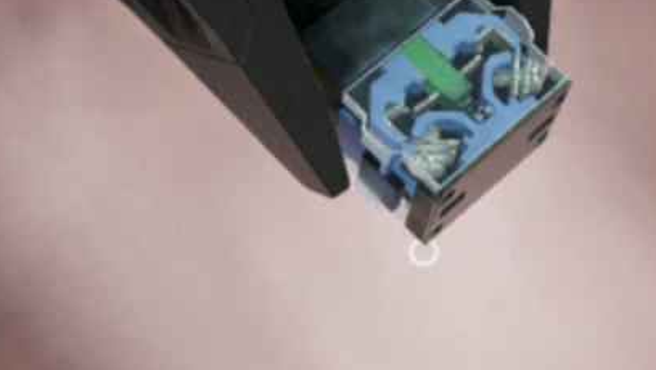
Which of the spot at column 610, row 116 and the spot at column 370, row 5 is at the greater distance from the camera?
spot at column 610, row 116

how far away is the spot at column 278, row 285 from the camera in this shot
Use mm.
345

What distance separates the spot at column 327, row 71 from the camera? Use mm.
255

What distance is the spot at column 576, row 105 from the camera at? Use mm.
357

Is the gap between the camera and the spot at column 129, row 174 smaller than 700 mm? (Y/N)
Y

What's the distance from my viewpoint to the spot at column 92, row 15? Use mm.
379

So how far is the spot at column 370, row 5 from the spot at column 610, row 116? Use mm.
113

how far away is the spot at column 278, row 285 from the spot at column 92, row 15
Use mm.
88

